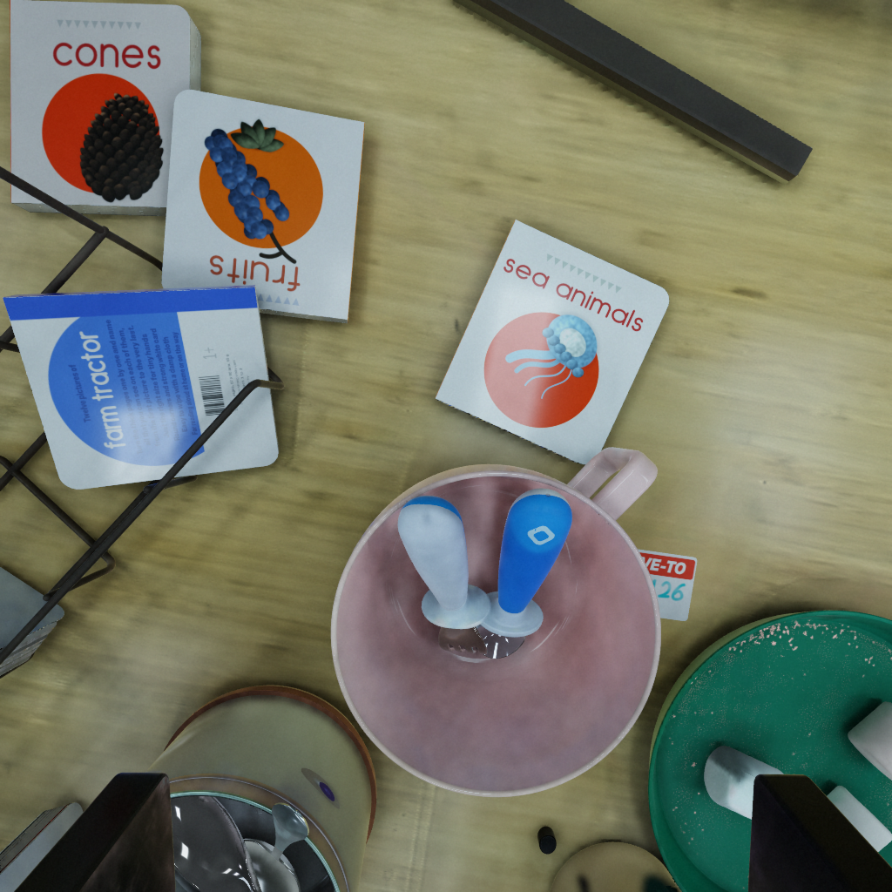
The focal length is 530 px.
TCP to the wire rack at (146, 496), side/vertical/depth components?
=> I'd say 0.134 meters left, 0.022 meters up and 0.145 meters forward.
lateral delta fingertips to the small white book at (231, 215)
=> Close to 0.108 meters left.
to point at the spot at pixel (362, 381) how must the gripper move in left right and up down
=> The move is 0.047 meters left and 0.074 meters up.
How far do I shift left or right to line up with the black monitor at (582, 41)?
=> That's 0.065 meters right.
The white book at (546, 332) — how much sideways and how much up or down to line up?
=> Approximately 0.049 meters right and 0.099 meters up.
